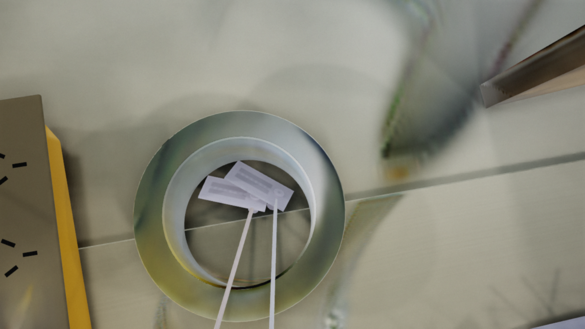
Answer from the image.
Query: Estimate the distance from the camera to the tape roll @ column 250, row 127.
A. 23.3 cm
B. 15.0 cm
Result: A
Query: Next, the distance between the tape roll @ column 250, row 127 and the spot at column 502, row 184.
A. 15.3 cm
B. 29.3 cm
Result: A
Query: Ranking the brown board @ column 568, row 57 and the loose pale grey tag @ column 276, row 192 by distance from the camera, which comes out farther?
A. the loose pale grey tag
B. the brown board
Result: A
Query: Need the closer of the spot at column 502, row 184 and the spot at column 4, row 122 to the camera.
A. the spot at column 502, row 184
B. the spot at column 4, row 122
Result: B
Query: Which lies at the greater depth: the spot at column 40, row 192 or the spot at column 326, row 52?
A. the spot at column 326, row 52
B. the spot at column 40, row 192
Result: A
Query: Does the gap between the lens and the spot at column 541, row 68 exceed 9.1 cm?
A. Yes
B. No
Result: A
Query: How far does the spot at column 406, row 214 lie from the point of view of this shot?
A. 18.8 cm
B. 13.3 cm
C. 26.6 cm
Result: C
